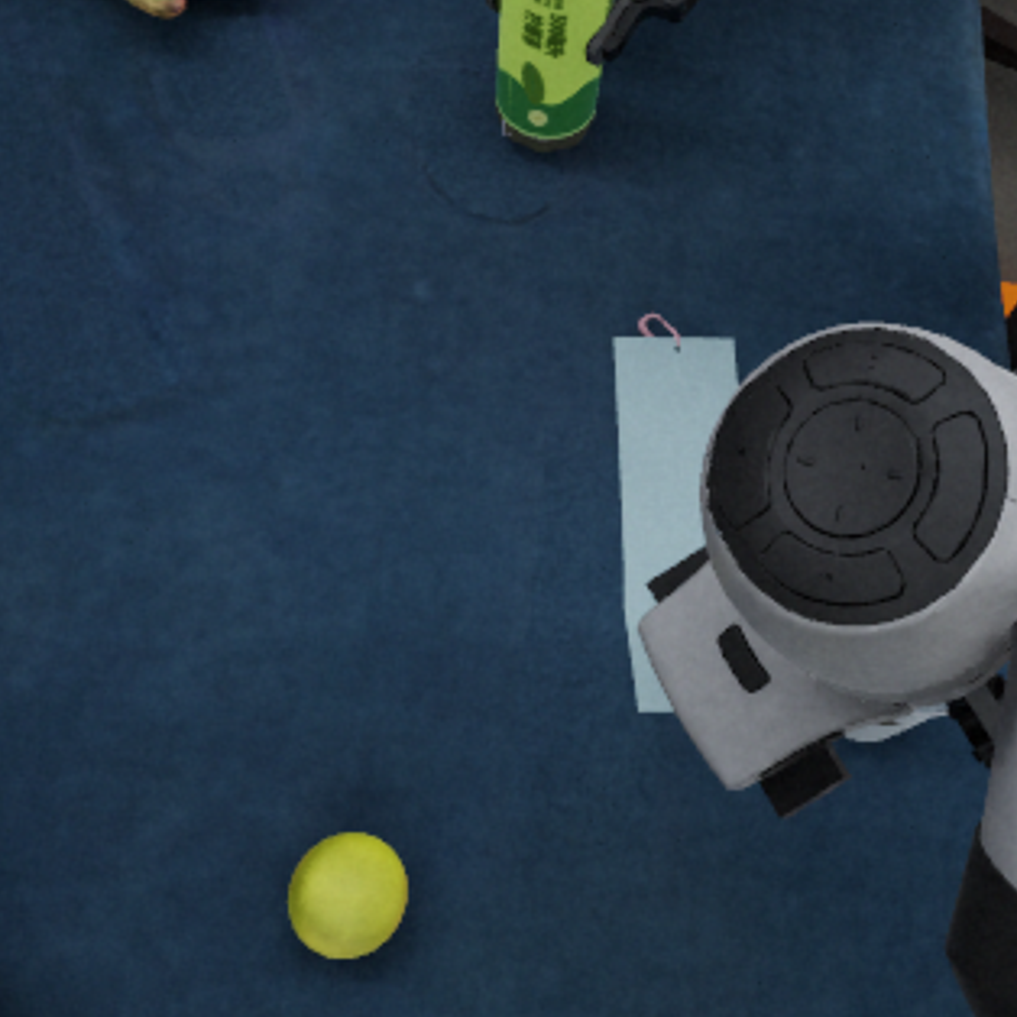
the yellow ball physical width	0.050 m
